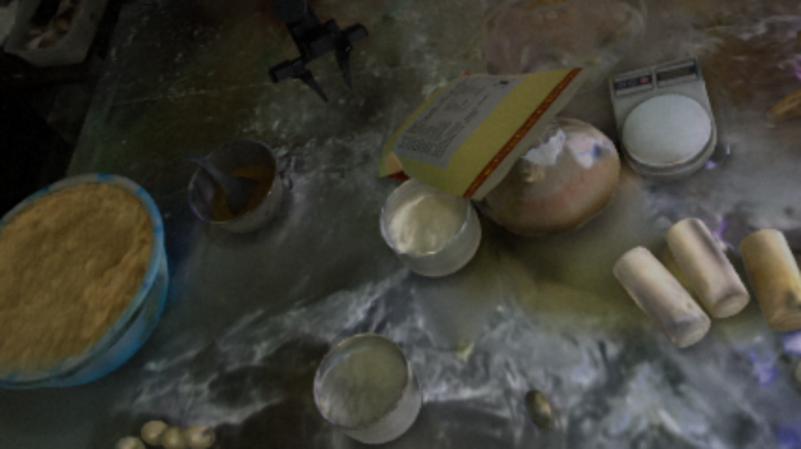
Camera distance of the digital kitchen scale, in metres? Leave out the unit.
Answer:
1.90
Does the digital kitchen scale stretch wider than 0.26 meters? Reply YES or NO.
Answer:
NO
